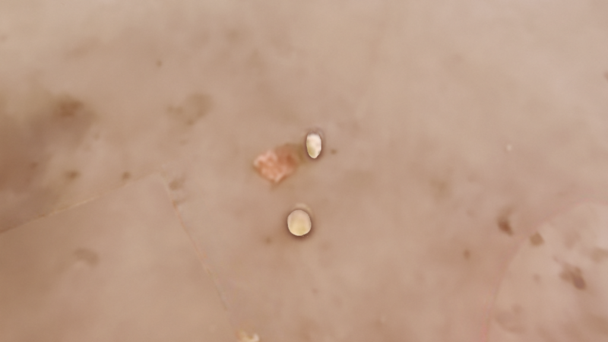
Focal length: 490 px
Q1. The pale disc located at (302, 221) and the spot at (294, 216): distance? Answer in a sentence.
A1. The direct distance between the pale disc located at (302, 221) and the spot at (294, 216) works out to 15 millimeters.

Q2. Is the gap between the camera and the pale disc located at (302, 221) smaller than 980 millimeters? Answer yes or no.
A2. yes

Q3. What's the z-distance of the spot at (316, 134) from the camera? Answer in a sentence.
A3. Along the camera's viewing axis, the spot at (316, 134) is 786 millimeters out.

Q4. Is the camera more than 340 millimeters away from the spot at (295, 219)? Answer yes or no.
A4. yes

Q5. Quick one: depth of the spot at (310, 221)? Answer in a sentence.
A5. The camera depth at the spot at (310, 221) is 722 millimeters.

